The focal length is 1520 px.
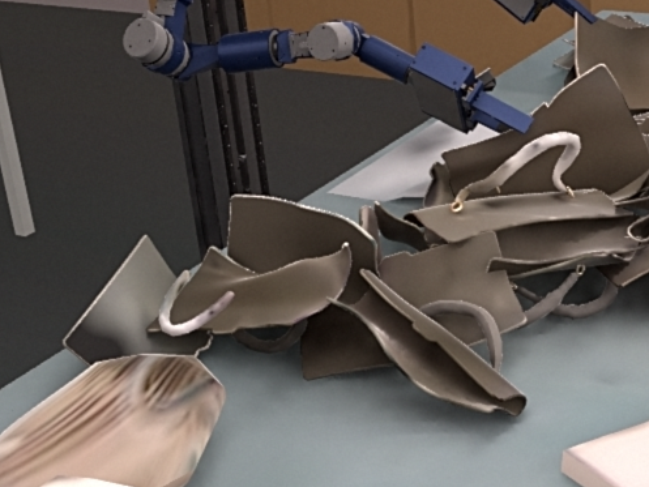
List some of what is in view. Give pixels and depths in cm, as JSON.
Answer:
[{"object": "taupe leather panel", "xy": [426, 351], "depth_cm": 184.1}]

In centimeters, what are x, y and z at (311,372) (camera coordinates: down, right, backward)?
(16.2, -1.6, -190.1)

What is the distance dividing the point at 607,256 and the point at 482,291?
0.165 metres

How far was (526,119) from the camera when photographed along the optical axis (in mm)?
2180

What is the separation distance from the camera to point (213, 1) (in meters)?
2.966

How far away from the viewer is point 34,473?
1613mm

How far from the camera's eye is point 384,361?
1877mm

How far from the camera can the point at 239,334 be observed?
200.0 centimetres

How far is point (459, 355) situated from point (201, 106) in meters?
1.330

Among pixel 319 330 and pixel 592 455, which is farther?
pixel 319 330

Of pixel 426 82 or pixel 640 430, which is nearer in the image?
pixel 640 430

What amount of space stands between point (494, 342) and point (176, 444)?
417mm

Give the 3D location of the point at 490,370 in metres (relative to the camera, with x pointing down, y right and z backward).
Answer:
(0.147, 0.193, -1.760)

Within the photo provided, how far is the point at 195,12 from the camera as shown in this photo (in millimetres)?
2891

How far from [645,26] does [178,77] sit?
35.79 inches

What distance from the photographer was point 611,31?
9.081 feet

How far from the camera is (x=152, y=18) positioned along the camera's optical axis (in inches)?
91.44
